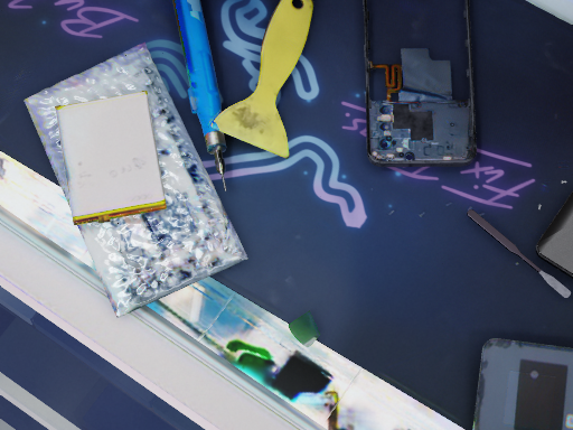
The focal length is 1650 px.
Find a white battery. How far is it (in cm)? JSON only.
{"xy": [94, 142], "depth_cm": 113.6}
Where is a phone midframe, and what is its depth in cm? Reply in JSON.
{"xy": [412, 117], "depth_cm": 115.1}
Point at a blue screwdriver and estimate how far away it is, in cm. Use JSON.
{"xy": [203, 67], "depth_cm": 114.8}
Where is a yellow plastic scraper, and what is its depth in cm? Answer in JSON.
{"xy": [280, 54], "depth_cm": 116.5}
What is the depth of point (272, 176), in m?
1.140
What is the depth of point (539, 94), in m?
1.160
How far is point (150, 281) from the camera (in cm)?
110.6
